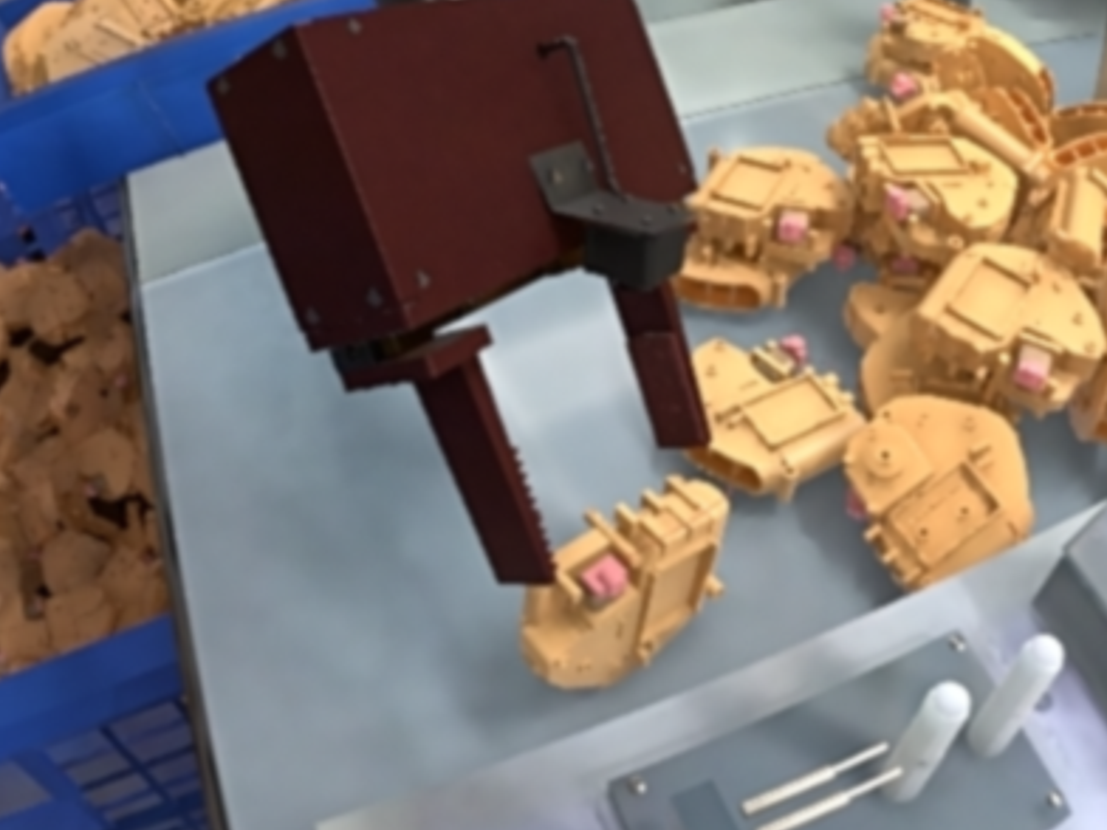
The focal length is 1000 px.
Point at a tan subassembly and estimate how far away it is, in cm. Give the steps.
Location: (611, 605)
Opposite edges: (533, 668), (718, 491)
Size in the image = sqrt((718 - 533)**2 + (668 - 491)**2) = 256 px
Actual size ~ 8.9 cm
Depth = focal length * actual size / size in the image = 1000 * 8.9 / 256 = 34.8 cm
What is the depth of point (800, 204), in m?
0.455
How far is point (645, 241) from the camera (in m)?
0.267
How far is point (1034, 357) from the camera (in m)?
0.352
